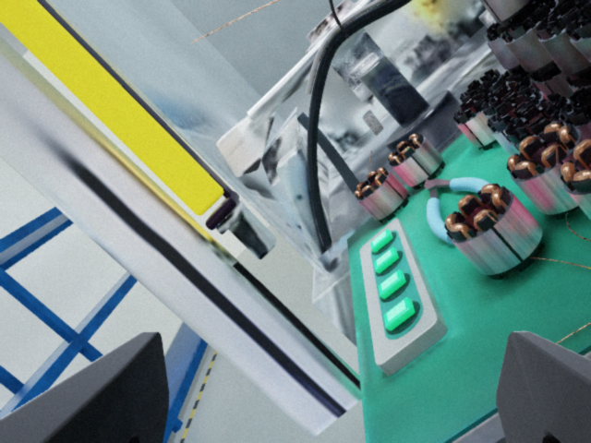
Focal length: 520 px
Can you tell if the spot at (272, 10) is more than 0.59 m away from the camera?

yes

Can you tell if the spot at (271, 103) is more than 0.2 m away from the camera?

yes

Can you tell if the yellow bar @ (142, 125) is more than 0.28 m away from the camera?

yes

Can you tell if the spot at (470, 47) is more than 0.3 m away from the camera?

yes

